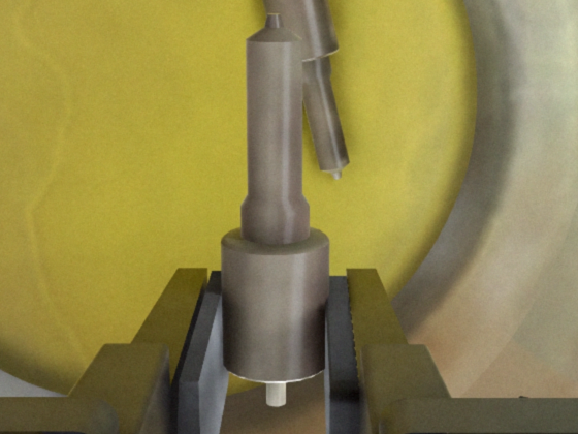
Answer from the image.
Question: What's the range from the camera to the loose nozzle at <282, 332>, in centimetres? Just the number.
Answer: 14

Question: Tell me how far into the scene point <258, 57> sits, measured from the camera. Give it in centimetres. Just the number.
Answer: 14

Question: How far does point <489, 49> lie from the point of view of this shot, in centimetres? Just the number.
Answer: 25

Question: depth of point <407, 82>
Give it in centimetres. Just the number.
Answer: 25

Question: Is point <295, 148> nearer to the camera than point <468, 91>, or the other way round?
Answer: point <295, 148>

